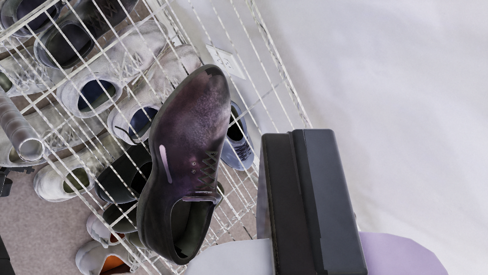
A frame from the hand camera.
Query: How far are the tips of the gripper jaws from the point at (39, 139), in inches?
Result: approx. 15.2 in
